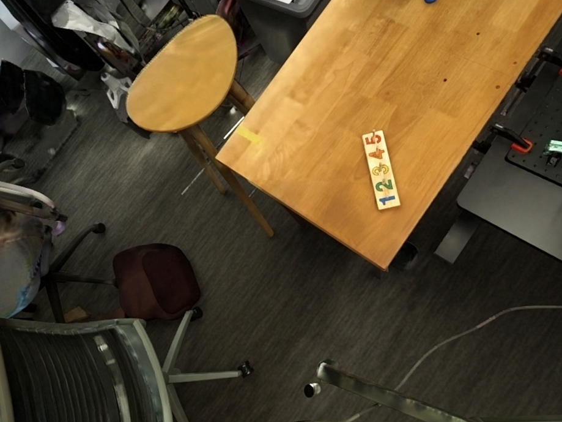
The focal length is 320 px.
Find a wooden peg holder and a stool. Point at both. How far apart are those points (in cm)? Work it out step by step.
Wooden peg holder: pixel (388, 184), depth ≈ 81.1 cm
Stool: pixel (192, 81), depth ≈ 99.5 cm
Offset across the image ≈ 67.8 cm
Depth offset = 99.5 - 81.1 = 18.4 cm
Straight-line distance = √(offset across the image² + depth offset²) = √(67.8² + 18.4²) = 70.3 cm
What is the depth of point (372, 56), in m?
0.909
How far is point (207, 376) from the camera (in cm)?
148.2
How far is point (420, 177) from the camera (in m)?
0.809
